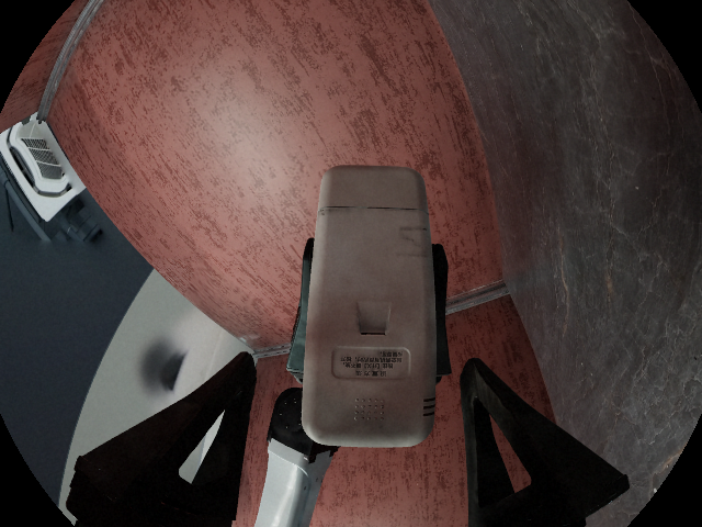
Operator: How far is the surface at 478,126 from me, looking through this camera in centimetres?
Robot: about 38.4 centimetres
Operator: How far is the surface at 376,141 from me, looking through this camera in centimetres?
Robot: about 44.7 centimetres
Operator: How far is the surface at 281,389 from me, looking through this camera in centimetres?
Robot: about 83.0 centimetres
